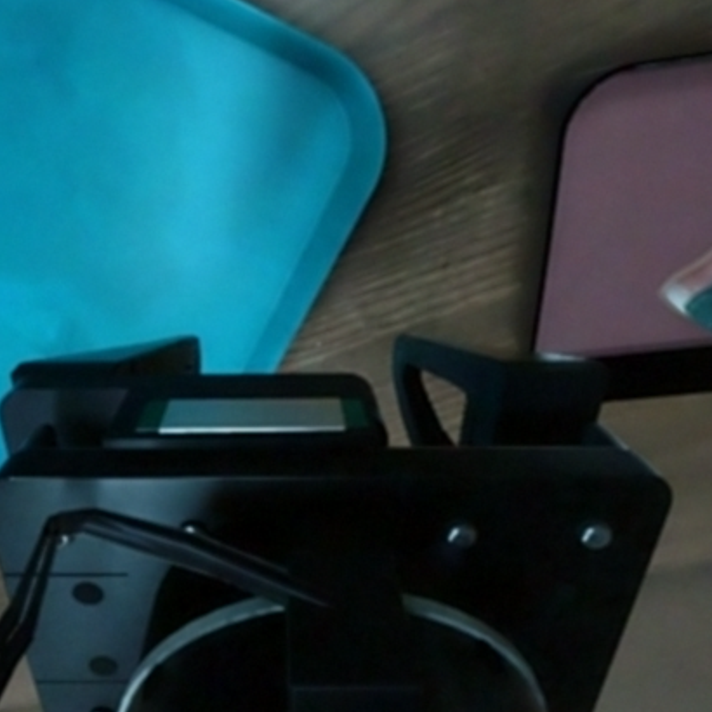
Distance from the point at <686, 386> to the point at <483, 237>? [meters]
about 0.145 m

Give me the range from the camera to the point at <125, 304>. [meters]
about 0.276 m

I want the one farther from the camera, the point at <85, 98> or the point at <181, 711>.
the point at <85, 98>

